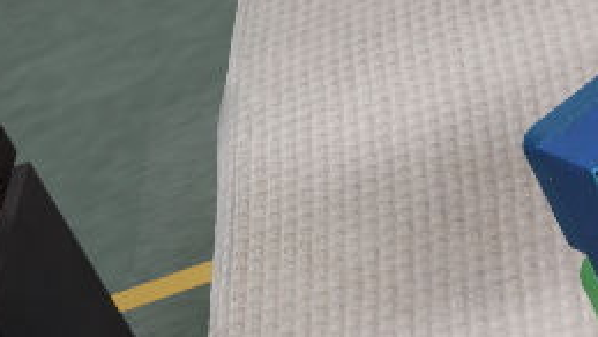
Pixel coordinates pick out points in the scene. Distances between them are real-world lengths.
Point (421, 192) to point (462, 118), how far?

0.06 meters

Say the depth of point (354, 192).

1.23 meters

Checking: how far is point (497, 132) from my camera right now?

1.23 meters

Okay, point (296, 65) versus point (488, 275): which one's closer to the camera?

point (488, 275)

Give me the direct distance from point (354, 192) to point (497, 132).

0.07 meters

